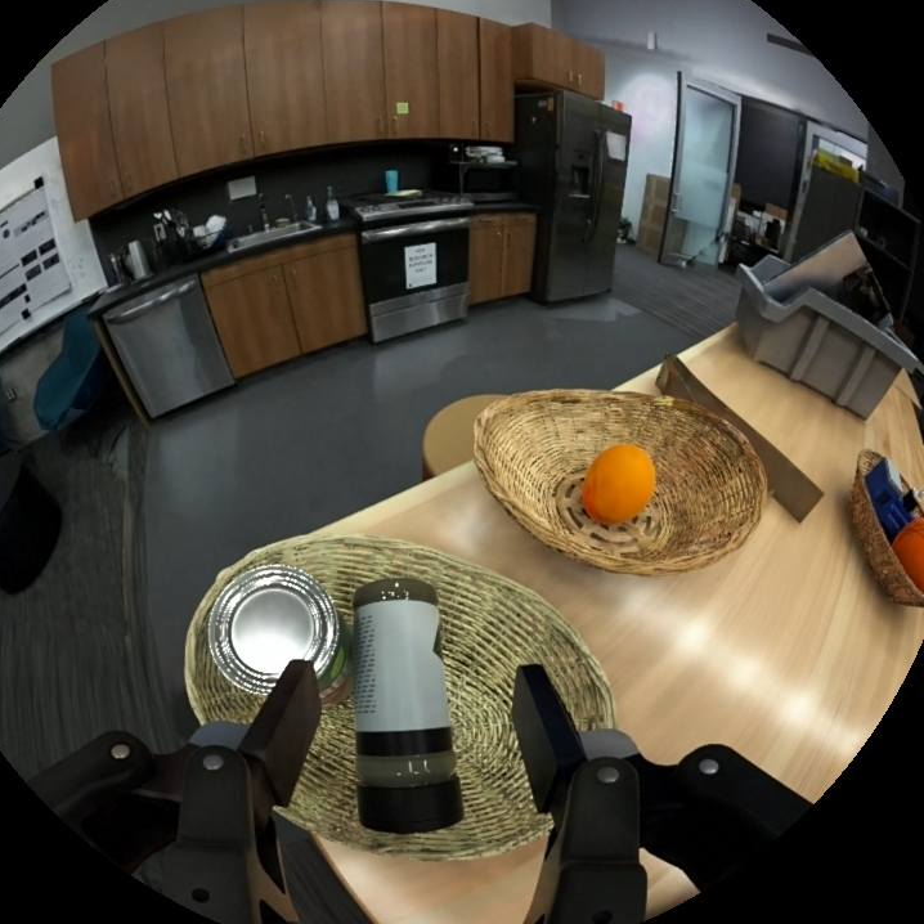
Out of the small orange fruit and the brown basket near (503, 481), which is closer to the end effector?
brown basket
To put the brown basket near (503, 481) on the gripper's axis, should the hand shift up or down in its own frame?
up
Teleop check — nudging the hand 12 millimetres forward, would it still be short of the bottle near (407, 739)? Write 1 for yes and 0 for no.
1
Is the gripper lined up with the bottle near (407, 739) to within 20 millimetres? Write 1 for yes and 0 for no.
0
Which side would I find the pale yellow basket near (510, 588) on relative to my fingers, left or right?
right
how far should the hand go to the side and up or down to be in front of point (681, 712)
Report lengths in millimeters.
right 168, down 112
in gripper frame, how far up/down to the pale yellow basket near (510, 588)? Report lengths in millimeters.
down 14
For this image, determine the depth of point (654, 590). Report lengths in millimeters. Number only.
222
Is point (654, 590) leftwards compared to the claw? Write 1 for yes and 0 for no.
0
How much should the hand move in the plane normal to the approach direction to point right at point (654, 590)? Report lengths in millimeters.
right 170, down 46
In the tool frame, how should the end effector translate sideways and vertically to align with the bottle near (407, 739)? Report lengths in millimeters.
left 6, down 53
